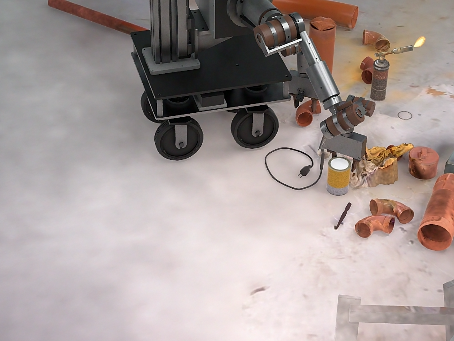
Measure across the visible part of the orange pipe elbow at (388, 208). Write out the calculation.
Actual span ~ 16.7 cm
Edge pixels: (369, 203), (413, 216)
Span in pixels = sqrt((413 - 369)**2 + (216 - 203)**2) = 46 px
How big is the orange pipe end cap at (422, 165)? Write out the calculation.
Actual span ~ 13.3 cm
Edge pixels: (420, 179), (425, 146)
Span in pixels = sqrt((425 - 420)**2 + (179 - 146)**2) = 33 px
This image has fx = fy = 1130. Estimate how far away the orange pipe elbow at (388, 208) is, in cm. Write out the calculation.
Depth = focal length * actual span / span in pixels = 1130 * 16.7 / 46 = 410.2 cm
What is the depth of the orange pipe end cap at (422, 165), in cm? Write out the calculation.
Depth = focal length * actual span / span in pixels = 1130 * 13.3 / 33 = 455.4 cm
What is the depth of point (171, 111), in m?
4.151
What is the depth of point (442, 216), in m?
3.964
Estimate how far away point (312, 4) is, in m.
5.168
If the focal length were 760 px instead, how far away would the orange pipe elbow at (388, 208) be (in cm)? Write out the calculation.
Depth = focal length * actual span / span in pixels = 760 * 16.7 / 46 = 275.9 cm
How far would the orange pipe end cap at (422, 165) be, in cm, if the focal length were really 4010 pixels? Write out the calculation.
Depth = focal length * actual span / span in pixels = 4010 * 13.3 / 33 = 1616.2 cm
